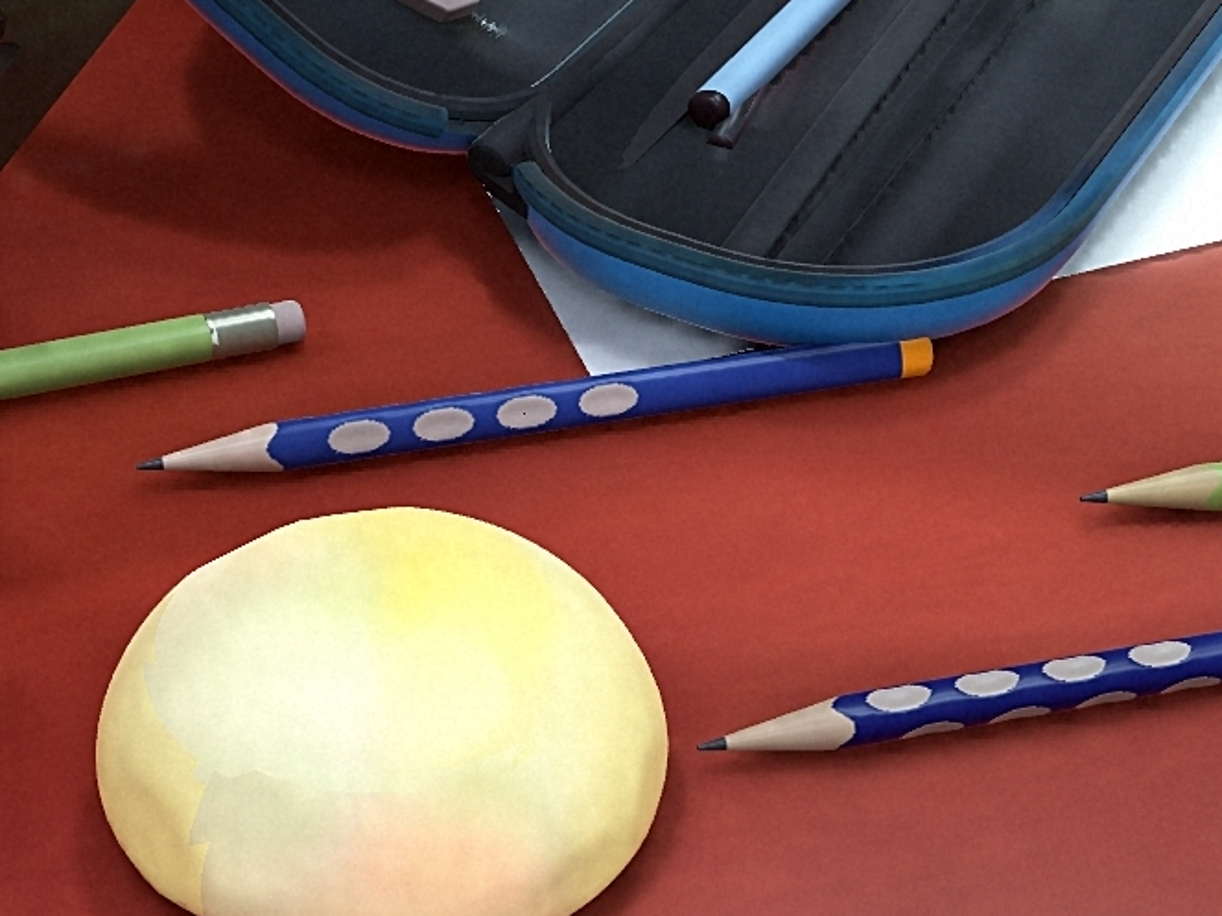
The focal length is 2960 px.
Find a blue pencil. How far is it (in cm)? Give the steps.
Location: (708, 378)
Endpoints: (136, 468), (932, 348)
Apparent size = √((932 − 136)² + (468 − 348)²) = 805 px
True size ≈ 13.0 cm
Distance = focal length × true size ÷ apparent size = 2960 × 13.0 ÷ 805 = 47.8 cm
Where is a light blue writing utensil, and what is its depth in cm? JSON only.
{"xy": [780, 41], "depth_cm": 52.9}
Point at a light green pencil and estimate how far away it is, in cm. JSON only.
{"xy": [50, 356], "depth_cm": 46.7}
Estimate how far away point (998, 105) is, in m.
0.523
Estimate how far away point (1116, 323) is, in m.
0.505
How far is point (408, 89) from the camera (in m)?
0.495
